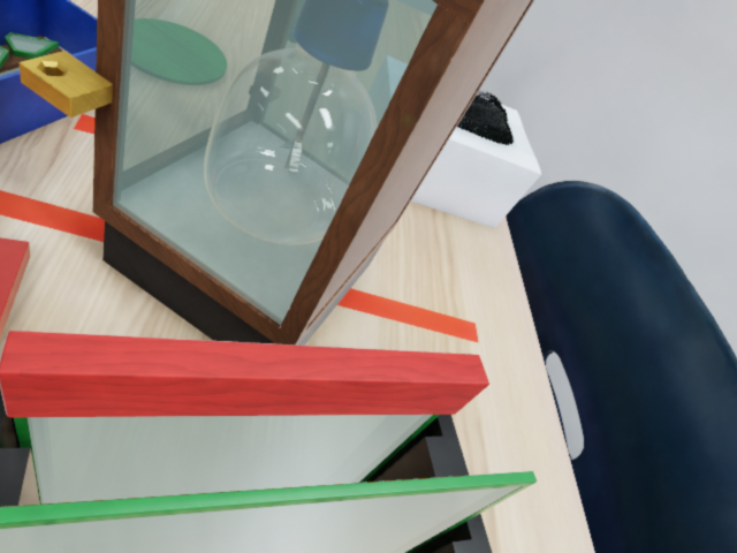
The distance from the camera to the point at (501, 535) is 0.31 meters.
The distance from the camera to the point at (326, 237) is 0.23 meters.
The distance from the camera to the point at (684, 43) is 0.84 meters.
The distance from the camera to the point at (675, 432) is 0.40 meters.
The distance from the camera to the point at (691, 59) is 0.84 meters.
The distance from the camera to the point at (556, 376) is 1.20 meters.
Looking through the camera, the point at (485, 551) is about 0.16 meters away.
